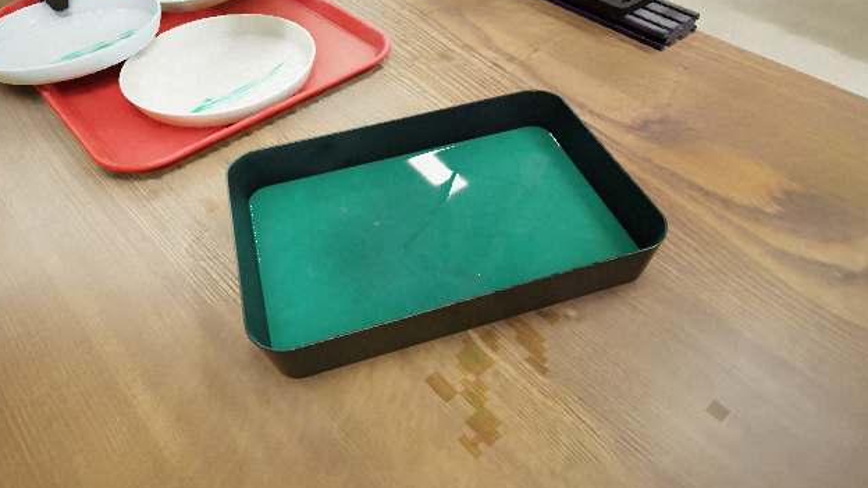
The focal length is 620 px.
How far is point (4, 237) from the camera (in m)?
0.47
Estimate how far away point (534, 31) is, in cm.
66.2
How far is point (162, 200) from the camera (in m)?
0.49
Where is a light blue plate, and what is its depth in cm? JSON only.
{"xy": [70, 46], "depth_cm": 62.7}
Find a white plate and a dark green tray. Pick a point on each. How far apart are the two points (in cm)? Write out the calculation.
White plate: at (221, 72), depth ≈ 61.4 cm
Dark green tray: at (388, 214), depth ≈ 45.4 cm
Gap in the image plane ≈ 22.4 cm
Depth gap = 61.4 - 45.4 = 16.0 cm
Distance = sqrt(gap in the image plane^2 + depth gap^2) = sqrt(22.4^2 + 16.0^2) = 27.5 cm
